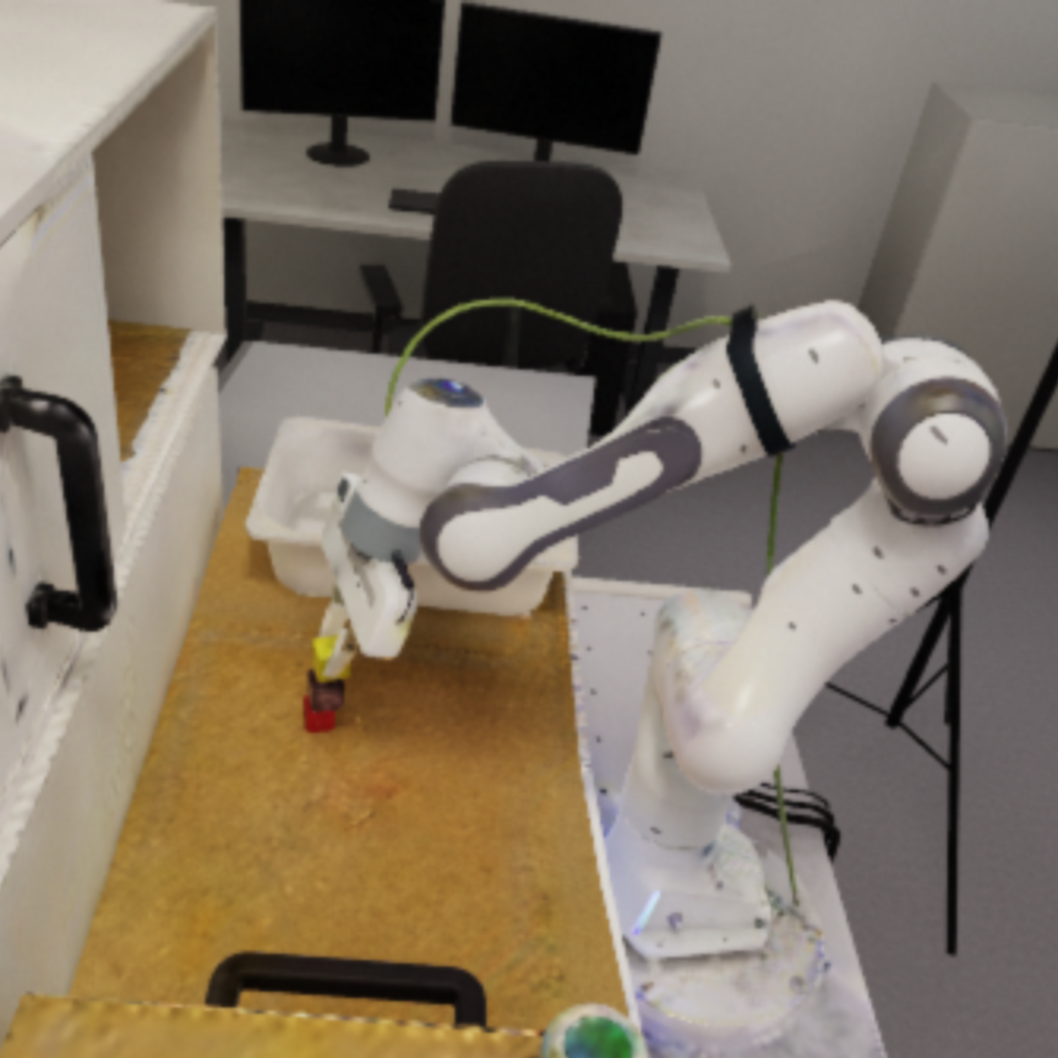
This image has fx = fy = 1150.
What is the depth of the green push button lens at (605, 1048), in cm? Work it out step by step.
Physical size ≈ 4.2 cm
Opposite edges: (566, 1048), (630, 1048)
Size in pixels = 630 − 566 = 64 px
Distance = focal length × physical size ÷ size in pixels = 1150 × 4.2 ÷ 64 = 75.5 cm
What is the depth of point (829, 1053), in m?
1.270
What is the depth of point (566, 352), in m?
3.014
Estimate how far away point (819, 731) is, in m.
2.884
